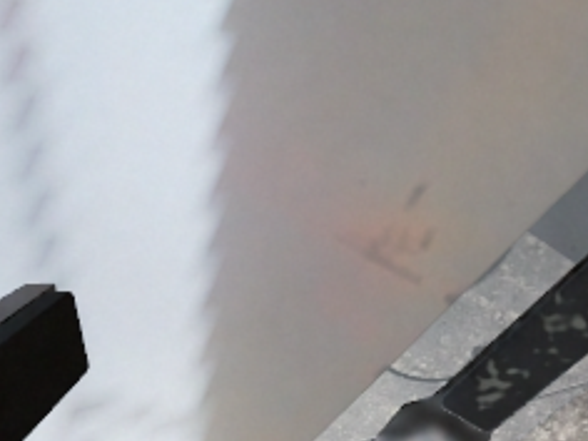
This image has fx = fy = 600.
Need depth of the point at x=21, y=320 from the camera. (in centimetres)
Roughly 7.7 centimetres.
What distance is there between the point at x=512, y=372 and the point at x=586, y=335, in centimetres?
Roughly 2.0 centimetres.
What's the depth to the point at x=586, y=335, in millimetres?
Roughly 126 millimetres.
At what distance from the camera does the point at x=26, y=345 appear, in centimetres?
Roughly 7.5 centimetres.
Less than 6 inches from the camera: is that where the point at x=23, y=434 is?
Yes.
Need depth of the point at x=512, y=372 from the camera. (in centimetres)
Roughly 13.6 centimetres.
